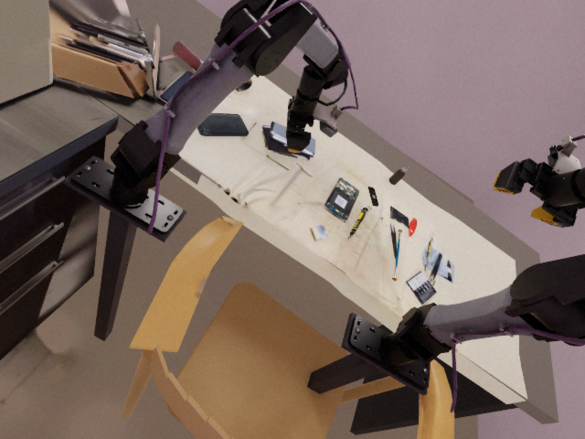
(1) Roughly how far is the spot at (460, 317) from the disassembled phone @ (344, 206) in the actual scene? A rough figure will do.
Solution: About 44 centimetres.
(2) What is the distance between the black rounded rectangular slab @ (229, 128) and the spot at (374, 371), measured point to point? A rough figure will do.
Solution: 67 centimetres or so.
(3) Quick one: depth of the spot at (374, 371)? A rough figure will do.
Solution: I'd say 81 centimetres.
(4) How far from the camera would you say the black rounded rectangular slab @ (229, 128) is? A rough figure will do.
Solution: I'd estimate 92 centimetres.
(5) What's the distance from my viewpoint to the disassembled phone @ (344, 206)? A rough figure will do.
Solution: Somewhere near 97 centimetres.
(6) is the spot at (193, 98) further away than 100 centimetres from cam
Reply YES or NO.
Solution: NO
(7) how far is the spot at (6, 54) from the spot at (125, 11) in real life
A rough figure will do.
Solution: About 38 centimetres apart.
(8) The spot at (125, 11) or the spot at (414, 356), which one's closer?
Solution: The spot at (414, 356) is nearer the lens.
